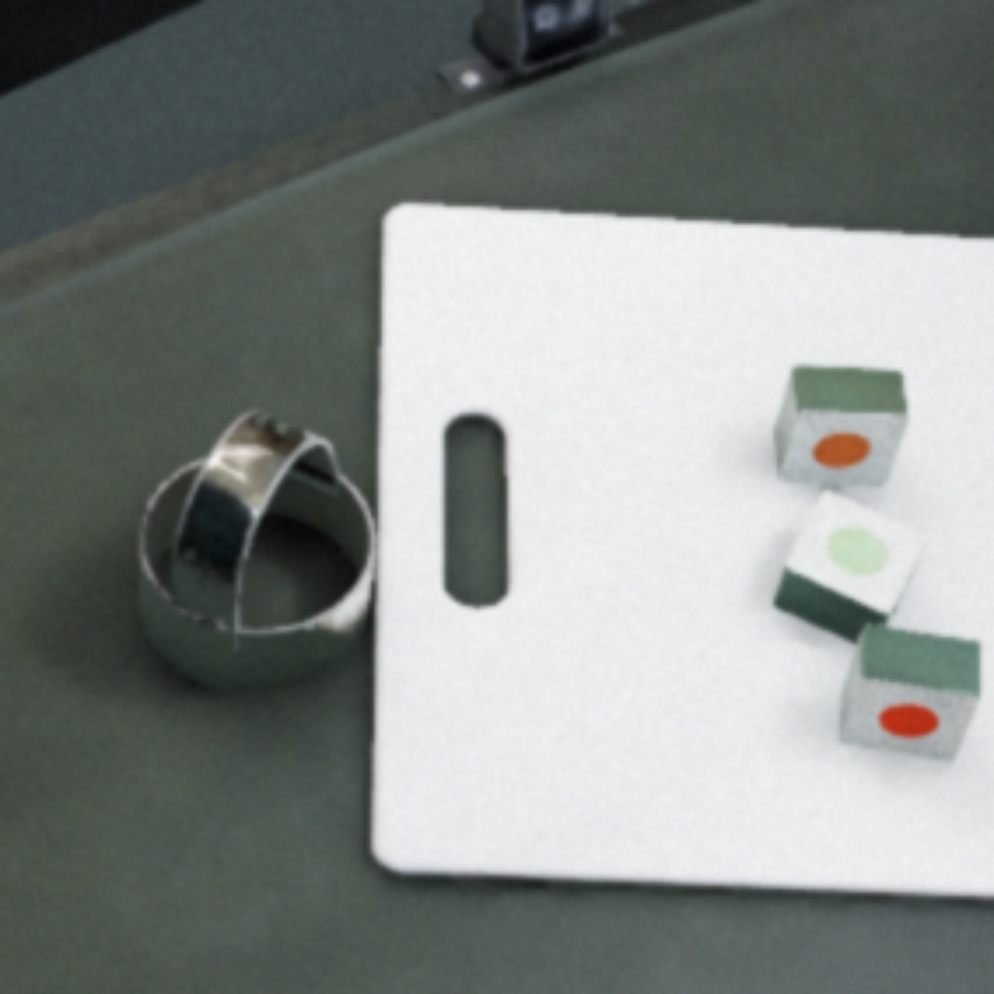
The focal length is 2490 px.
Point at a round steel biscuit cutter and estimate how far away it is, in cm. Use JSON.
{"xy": [225, 498], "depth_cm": 74.1}
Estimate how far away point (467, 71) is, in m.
0.966
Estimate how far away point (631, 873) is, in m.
0.748
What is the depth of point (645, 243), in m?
0.908
